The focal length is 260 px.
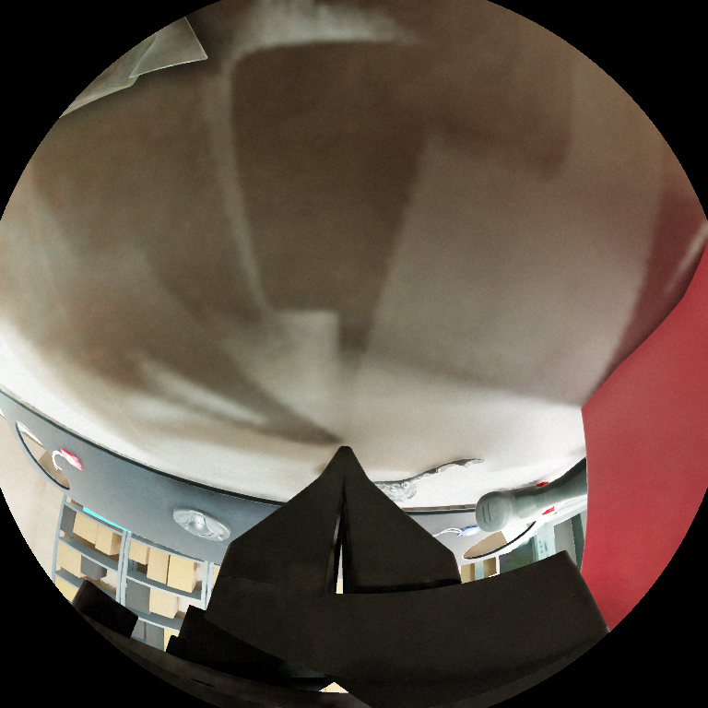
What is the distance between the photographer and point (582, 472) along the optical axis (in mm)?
160

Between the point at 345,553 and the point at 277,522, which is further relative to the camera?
the point at 345,553

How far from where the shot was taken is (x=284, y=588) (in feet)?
0.09

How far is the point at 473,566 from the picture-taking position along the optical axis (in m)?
0.90

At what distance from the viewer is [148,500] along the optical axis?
0.24m

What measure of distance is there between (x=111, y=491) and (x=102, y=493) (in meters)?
0.04

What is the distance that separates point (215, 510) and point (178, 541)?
201 millimetres

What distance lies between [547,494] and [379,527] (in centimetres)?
27.9

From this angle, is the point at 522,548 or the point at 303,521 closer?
the point at 303,521

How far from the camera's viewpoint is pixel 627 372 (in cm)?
6.1

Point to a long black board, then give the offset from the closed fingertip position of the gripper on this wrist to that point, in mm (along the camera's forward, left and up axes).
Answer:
(122,494), offset (130, 347, -167)

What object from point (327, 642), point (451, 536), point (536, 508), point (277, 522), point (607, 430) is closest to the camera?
point (327, 642)

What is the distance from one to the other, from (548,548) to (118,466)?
1.18m

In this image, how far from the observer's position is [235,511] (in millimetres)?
251

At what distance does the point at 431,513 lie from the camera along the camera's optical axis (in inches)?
11.33

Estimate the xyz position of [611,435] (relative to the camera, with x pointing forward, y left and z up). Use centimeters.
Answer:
(6.4, -10.3, -3.3)

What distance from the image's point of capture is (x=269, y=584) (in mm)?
29

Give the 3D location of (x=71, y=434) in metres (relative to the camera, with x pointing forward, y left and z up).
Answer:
(0.191, 0.386, -0.110)
